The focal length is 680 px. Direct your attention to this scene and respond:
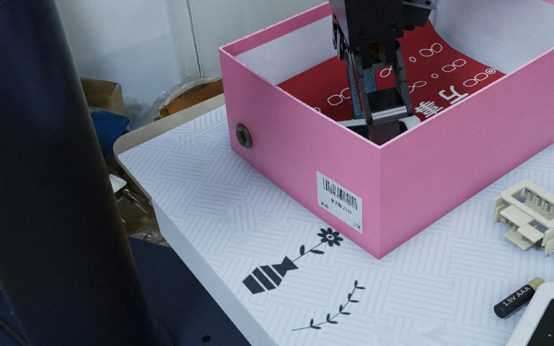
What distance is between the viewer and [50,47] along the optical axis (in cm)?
61.9

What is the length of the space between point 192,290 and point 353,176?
2.050 ft

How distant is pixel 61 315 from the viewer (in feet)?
2.532

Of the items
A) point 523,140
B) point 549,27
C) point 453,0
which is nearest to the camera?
point 523,140

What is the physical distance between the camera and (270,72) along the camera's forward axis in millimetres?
630

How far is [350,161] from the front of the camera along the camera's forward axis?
0.489 metres

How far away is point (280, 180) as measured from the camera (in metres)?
0.591

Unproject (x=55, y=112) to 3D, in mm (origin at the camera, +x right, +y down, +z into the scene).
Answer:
(-210, -58, 642)

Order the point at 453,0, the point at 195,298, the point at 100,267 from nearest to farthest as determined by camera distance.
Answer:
1. the point at 453,0
2. the point at 100,267
3. the point at 195,298

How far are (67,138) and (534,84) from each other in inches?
16.99

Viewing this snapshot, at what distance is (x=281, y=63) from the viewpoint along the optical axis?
0.634m

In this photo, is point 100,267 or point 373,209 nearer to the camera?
point 373,209

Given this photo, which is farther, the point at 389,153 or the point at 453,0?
the point at 453,0

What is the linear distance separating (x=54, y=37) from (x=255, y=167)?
221 millimetres

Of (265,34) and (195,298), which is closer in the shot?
(265,34)

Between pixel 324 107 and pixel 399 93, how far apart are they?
13.9 cm

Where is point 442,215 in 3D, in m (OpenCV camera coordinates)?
(0.135, 0.035, 0.553)

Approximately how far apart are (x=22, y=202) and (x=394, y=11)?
1.345 feet

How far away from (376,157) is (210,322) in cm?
62.0

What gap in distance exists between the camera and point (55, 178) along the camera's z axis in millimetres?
671

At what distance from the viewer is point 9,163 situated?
638 millimetres

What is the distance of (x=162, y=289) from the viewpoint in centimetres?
107.0

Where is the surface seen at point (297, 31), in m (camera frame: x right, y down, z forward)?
(0.019, -0.131, 0.627)
